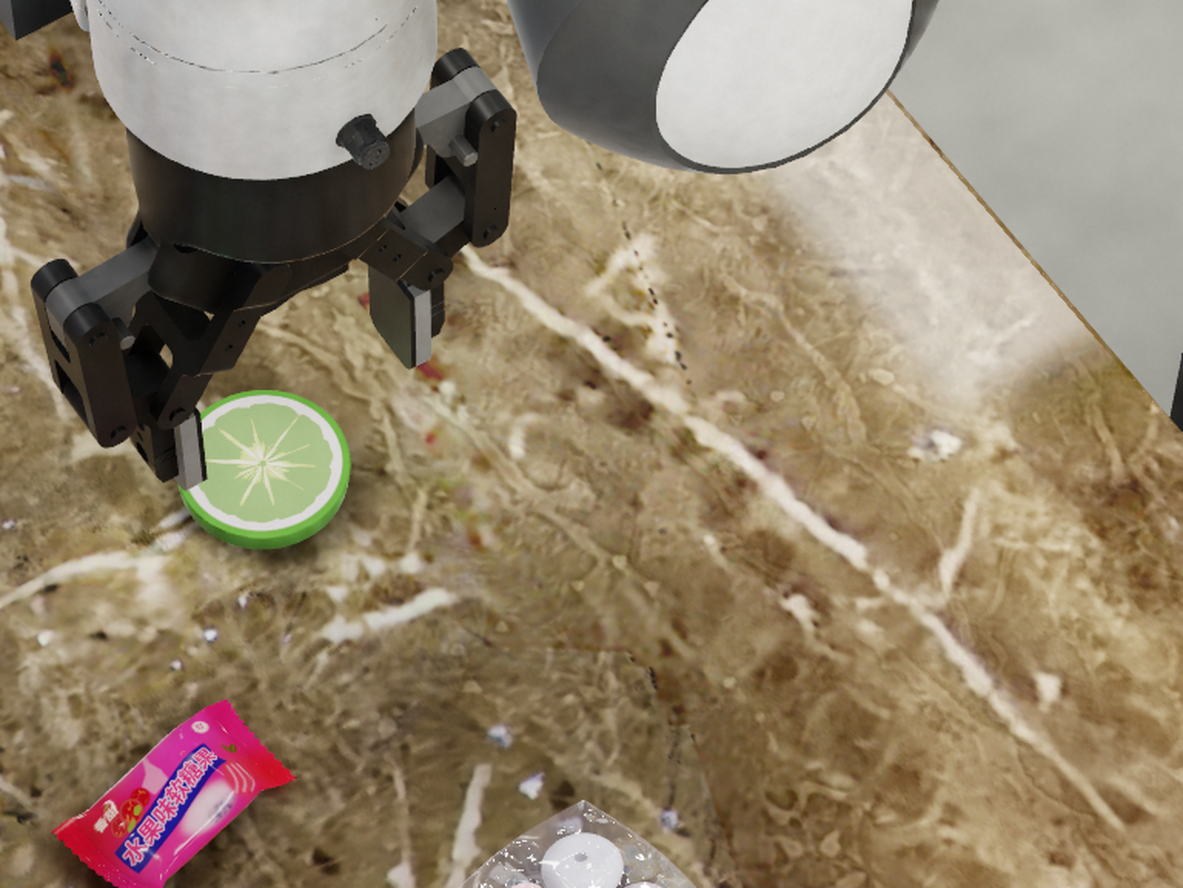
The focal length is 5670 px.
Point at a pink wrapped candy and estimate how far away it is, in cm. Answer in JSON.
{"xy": [219, 753], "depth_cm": 156.8}
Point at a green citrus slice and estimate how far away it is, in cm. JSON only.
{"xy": [251, 498], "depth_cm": 161.5}
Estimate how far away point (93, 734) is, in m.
1.584
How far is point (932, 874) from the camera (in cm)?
155.8
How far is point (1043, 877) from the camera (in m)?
1.557
